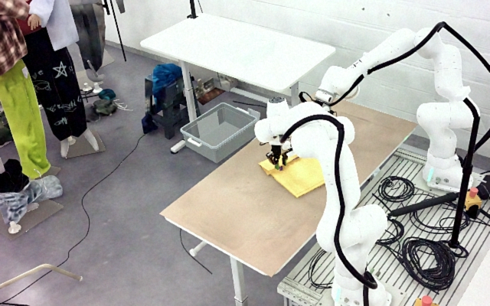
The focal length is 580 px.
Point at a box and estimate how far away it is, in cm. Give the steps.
Pixel: (220, 125)
Opposite edges: (192, 149), (248, 112)
Span in pixels = √((248 - 192)² + (149 - 112)²) = 67 px
Physical span ≈ 51.4 cm
Distance from the camera = focal length · physical span / span in pixels = 580 · 51.4 / 67 = 445.0 cm
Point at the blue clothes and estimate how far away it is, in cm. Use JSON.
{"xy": [171, 75], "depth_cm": 427.6}
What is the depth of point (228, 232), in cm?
232.6
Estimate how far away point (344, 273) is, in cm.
204.4
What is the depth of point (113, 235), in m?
3.679
